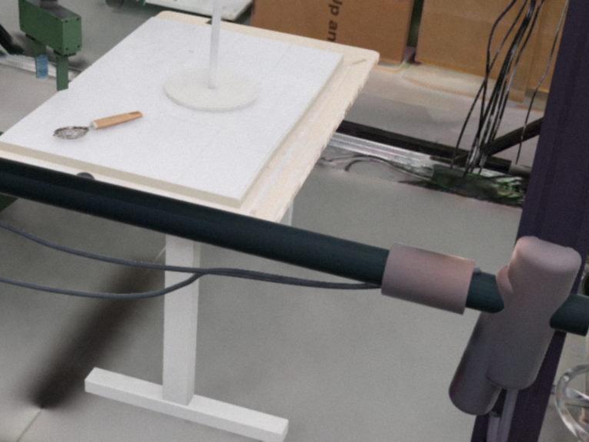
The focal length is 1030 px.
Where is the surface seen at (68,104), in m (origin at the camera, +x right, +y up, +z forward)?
(-0.475, 0.244, 2.176)

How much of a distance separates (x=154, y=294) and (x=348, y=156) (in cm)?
220.1

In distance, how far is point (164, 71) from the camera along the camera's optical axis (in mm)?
2370

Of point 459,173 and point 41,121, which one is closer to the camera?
point 41,121

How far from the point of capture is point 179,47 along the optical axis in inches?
98.64

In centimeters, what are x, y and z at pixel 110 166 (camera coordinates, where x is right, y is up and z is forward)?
(-34.9, 10.3, 196.4)

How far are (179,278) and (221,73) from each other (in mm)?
524

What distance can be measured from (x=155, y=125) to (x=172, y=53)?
0.394m

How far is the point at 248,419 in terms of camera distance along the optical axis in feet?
7.421

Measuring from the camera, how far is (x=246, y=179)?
1970 mm

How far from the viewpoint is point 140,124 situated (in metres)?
2.128

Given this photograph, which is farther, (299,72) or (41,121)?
(299,72)

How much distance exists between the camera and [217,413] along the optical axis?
227.1cm

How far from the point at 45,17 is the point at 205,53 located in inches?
22.18

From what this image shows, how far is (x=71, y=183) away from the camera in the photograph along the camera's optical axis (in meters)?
1.184

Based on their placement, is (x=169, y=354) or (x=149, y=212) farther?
(x=169, y=354)

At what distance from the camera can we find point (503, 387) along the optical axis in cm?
112.5
